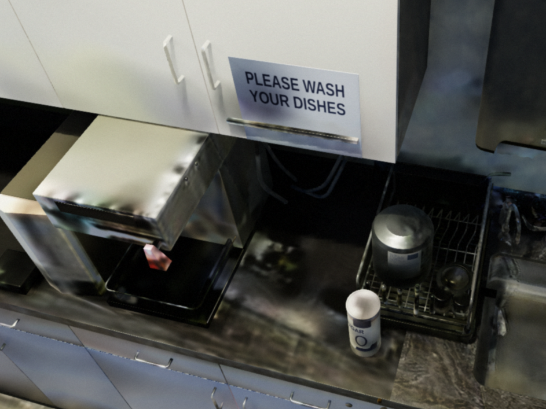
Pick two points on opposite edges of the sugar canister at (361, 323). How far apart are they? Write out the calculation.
Actual size ≈ 7.3 cm
Edges: (348, 323), (380, 323)
Size in the image = 380 − 348 = 32 px
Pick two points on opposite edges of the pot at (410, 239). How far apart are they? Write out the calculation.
Actual size ≈ 14.5 cm
Edges: (372, 246), (433, 246)
Size in the image = 433 − 372 = 61 px
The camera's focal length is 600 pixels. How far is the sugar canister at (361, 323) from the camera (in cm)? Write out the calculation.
Depth = focal length × actual size / size in the image = 600 × 7.3 / 32 = 136.9 cm
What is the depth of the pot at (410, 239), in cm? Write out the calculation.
Depth = focal length × actual size / size in the image = 600 × 14.5 / 61 = 142.6 cm
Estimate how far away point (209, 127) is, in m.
1.32
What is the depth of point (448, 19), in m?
1.34
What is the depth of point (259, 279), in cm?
160.9
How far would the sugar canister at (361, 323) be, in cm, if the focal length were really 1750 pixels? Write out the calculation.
Depth = focal length × actual size / size in the image = 1750 × 7.3 / 32 = 399.2 cm
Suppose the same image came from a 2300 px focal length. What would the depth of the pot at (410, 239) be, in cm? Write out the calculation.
Depth = focal length × actual size / size in the image = 2300 × 14.5 / 61 = 546.7 cm
